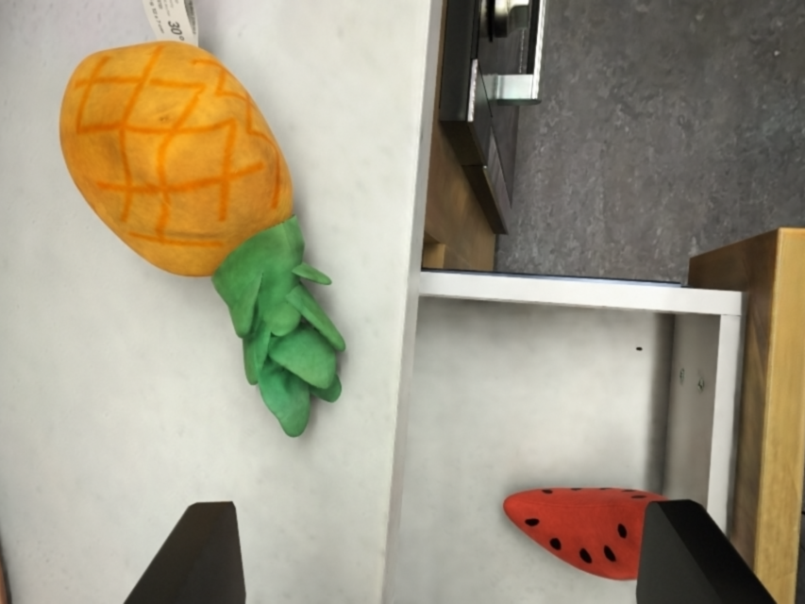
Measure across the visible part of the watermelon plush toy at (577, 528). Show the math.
True size ≈ 5.0 cm
Edges: (566, 562), (591, 488)
Apparent size = √((591 − 566)² + (562 − 488)²) = 78 px
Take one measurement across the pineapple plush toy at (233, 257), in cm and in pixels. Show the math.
True size ≈ 16.1 cm
Edges: (108, 49), (317, 397)
Apparent size = √((317 − 108)² + (397 − 49)²) = 406 px
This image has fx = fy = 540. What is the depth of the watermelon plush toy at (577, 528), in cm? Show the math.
Distance = focal length × true size / apparent size = 540 × 5.0 / 78 = 34.6 cm
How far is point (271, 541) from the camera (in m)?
0.266
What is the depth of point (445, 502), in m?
0.412
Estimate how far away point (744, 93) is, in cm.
103.5
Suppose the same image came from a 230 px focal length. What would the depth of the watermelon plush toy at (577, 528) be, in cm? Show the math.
Distance = focal length × true size / apparent size = 230 × 5.0 / 78 = 14.7 cm
